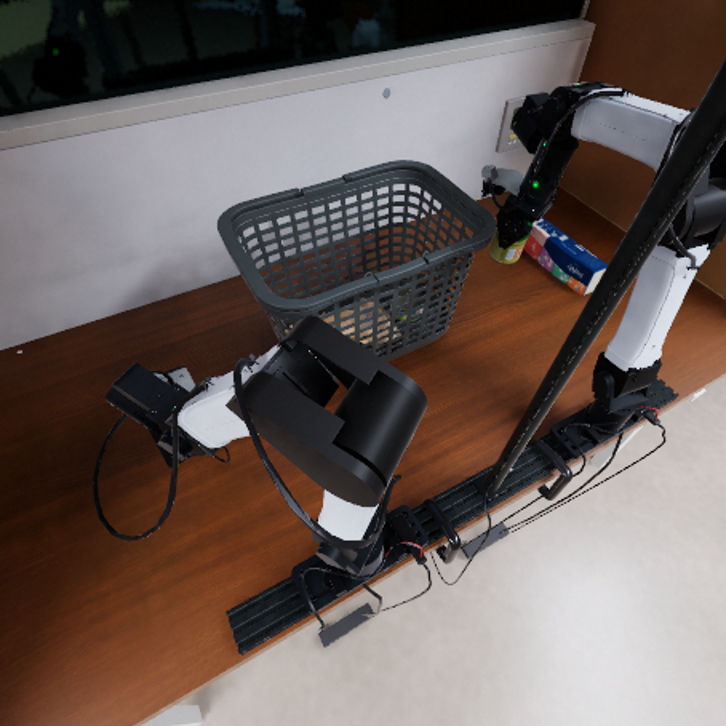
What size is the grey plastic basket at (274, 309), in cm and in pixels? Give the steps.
Physical size ~ 40.7 cm
Edges: (254, 298), (495, 232)
Size in pixels = sqrt((495 - 254)**2 + (298 - 232)**2) = 250 px
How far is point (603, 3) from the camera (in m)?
1.03
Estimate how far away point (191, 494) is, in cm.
72.7
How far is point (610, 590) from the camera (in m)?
1.34
